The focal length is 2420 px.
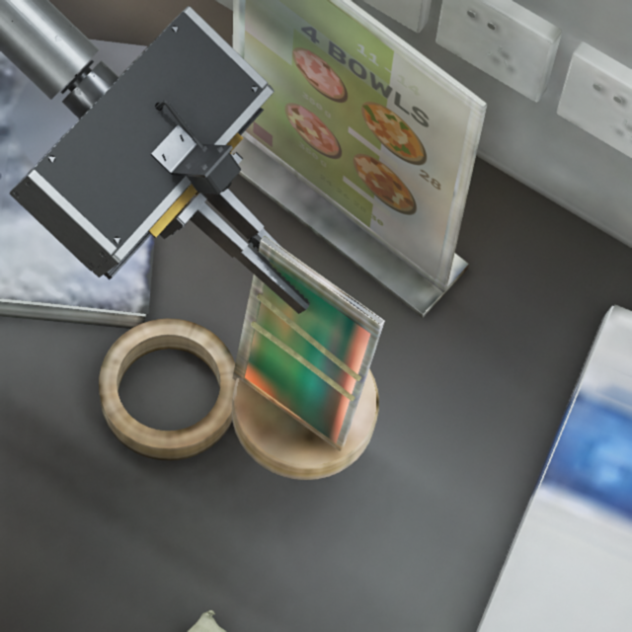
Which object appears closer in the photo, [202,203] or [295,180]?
[202,203]

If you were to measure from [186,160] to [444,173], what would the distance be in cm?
24.9

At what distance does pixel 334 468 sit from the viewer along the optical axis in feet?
5.53

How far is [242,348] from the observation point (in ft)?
5.42

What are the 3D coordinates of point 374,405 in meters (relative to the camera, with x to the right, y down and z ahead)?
(0.041, 0.063, 1.696)

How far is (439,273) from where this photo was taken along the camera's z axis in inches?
71.64

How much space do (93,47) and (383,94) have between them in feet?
0.79

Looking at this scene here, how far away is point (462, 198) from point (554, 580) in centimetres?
28.4

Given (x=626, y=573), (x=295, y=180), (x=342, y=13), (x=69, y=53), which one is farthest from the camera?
(x=295, y=180)

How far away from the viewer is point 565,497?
176.4cm

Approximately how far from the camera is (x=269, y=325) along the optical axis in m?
1.60

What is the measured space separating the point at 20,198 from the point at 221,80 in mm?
148

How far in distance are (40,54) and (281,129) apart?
1.206 feet

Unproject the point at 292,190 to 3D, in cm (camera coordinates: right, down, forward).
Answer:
(-1.8, -9.7, 187.2)

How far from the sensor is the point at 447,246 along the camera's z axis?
1.77m

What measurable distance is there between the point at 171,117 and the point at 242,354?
21.8 centimetres

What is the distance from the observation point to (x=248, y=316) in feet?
5.28

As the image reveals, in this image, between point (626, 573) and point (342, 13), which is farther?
point (626, 573)

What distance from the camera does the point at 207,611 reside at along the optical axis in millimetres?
1720

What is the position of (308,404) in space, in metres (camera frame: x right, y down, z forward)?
(-0.005, 0.060, 1.653)

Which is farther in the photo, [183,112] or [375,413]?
[375,413]

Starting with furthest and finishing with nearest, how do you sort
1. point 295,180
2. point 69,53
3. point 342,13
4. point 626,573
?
point 295,180 → point 626,573 → point 342,13 → point 69,53

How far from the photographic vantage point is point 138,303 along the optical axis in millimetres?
1821
